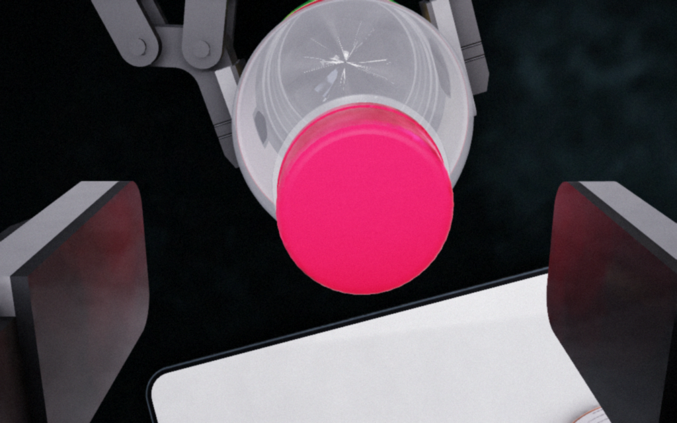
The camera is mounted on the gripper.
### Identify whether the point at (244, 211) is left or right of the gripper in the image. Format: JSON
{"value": "left"}

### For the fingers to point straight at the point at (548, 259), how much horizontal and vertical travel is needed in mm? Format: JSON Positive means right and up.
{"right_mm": 104, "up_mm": -97}

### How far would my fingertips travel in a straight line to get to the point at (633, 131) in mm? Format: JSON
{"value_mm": 305}

